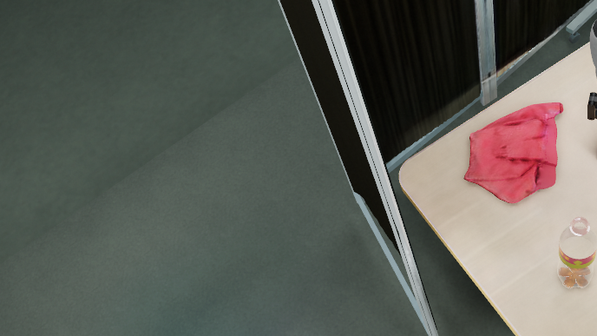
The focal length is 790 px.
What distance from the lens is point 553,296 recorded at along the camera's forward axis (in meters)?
1.508

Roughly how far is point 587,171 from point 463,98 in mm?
722

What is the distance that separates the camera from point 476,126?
1730 mm

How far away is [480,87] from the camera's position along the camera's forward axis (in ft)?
7.630

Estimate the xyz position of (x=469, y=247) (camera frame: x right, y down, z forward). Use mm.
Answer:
(346, 160, 1598)

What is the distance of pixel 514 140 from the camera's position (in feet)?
5.410

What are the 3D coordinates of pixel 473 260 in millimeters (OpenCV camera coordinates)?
(350, 184, 1583)

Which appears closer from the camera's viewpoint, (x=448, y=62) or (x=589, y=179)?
(x=589, y=179)

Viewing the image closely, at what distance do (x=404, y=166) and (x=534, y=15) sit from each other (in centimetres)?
79.6

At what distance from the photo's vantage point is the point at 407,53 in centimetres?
199.3

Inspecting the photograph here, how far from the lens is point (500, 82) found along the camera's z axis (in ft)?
7.775

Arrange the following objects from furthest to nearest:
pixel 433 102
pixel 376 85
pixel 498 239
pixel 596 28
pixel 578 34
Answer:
pixel 578 34, pixel 433 102, pixel 376 85, pixel 498 239, pixel 596 28

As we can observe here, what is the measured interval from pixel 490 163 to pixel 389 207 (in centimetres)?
36.1

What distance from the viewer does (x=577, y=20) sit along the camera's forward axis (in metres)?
2.466

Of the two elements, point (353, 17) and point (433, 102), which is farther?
point (433, 102)

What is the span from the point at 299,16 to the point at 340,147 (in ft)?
1.923

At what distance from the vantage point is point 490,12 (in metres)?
2.085
